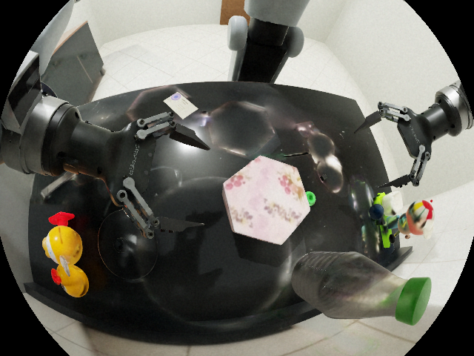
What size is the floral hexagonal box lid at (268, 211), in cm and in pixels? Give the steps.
True size ~ 14.5 cm
Edge pixels: (254, 159), (278, 244)
Size in pixels = sqrt((278 - 254)**2 + (244 - 159)**2) = 88 px
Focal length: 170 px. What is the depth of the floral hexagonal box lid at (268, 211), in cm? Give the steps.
Distance = focal length * true size / size in pixels = 170 * 14.5 / 88 = 28.0 cm
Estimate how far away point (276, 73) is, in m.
0.620
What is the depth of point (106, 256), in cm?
24.0
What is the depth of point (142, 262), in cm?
25.1
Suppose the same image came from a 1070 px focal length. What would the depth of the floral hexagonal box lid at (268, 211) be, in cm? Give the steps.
Distance = focal length * true size / size in pixels = 1070 * 14.5 / 88 = 176.3 cm
